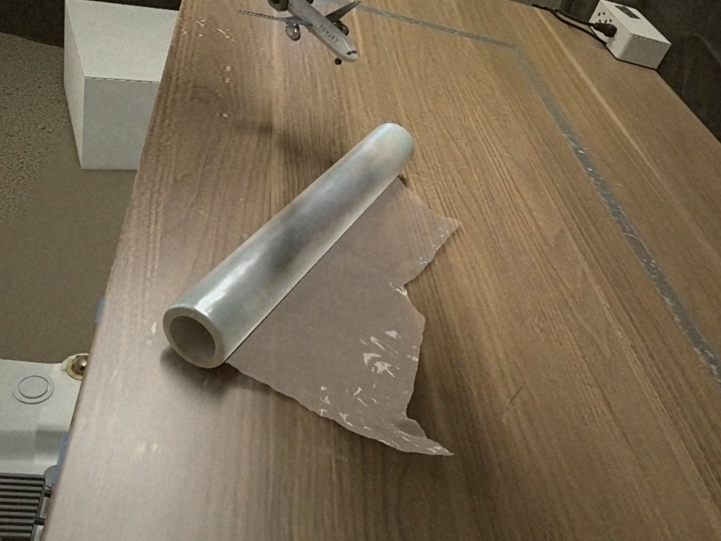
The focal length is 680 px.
**Range to point (397,71)? Give it in centimetres. Roughly is fine. Tell me briefly.**
That's 81 cm.

**Work out how far the white box at (629,47) is from the camera's viewpoint. Give it in centimetres. Roughly is fine. Tell me briefly.**
108 cm from the camera.

**Verify: the clear plastic wrap at (318,349) has smaller depth from the camera than point (234,199).**
yes

**is point (90,156) behind point (176,378) depth-wise**
yes

**Checking: how far is the white box at (629,47) from the clear plastic wrap at (318,349)? Give it in centimetres. Roughly is fine. Tell me briefly.**
Estimated: 87 cm.

**Give me the direct distance from point (587,319) to point (85,68). Give it in centimetres. Roughly is fine. Tell me briefly.**
Approximately 156 cm.

